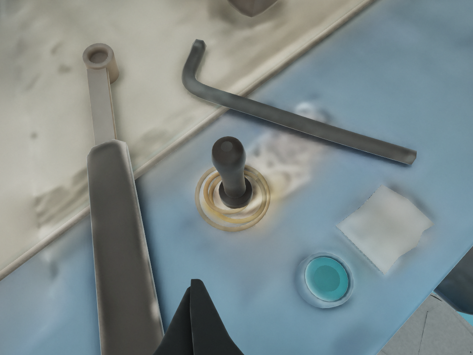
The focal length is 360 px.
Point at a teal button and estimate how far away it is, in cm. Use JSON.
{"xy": [320, 274], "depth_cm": 19.7}
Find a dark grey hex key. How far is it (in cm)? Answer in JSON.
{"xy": [198, 88], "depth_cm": 24.1}
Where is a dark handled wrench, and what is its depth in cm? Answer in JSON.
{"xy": [112, 230], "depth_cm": 20.1}
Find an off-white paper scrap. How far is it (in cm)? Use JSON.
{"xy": [382, 219], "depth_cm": 21.8}
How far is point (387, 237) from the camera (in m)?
0.213
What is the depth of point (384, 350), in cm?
64.3
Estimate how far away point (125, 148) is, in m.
0.217
